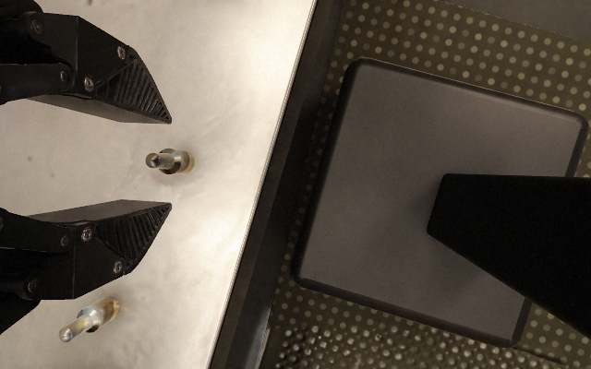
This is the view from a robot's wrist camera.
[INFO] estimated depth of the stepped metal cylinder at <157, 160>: 7.8 inches
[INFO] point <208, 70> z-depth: 9.4 inches
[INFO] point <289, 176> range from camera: 44.5 inches
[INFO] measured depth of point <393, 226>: 35.0 inches
